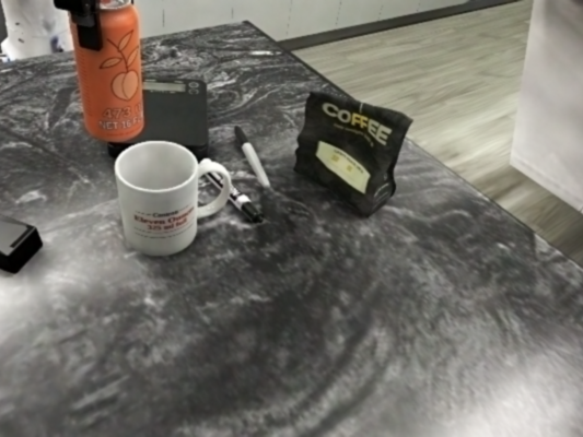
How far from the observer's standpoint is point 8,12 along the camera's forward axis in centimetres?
85.8

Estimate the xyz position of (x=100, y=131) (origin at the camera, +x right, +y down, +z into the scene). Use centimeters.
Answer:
(-21.7, -9.9, 54.4)

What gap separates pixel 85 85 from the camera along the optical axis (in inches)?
20.04

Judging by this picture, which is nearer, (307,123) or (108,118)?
(108,118)

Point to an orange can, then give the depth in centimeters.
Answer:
(115, 121), 53.6 centimeters

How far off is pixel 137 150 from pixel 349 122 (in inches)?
9.53

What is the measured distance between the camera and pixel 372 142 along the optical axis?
558 millimetres

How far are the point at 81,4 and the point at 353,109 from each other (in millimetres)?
293

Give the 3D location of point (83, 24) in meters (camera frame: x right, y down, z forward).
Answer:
(-0.191, -0.178, 0.441)

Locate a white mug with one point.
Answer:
(142, 178)

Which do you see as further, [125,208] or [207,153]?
[207,153]

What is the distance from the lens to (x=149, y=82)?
74.5cm

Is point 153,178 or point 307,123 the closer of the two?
point 153,178

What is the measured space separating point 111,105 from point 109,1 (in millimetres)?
104

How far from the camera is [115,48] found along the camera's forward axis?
1.574 ft

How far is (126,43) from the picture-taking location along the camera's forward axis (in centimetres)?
48.4

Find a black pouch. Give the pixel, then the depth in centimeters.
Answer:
[364,166], 58.1 centimeters

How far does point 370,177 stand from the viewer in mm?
576

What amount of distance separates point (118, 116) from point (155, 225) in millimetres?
140

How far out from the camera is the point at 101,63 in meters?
0.486
